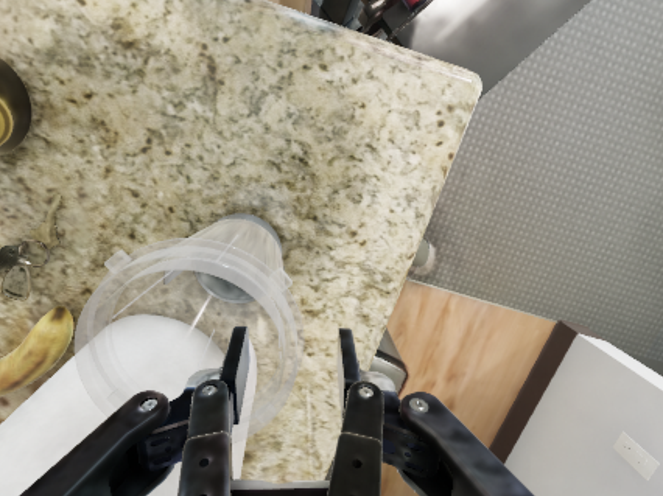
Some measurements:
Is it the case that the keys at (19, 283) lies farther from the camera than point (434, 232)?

no

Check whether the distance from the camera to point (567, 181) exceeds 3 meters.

no

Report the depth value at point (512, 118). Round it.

1.3 meters

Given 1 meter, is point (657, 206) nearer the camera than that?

no

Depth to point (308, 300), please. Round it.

0.3 meters

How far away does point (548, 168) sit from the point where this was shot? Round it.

1.3 meters

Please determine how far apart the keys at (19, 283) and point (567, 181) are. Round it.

1.6 meters

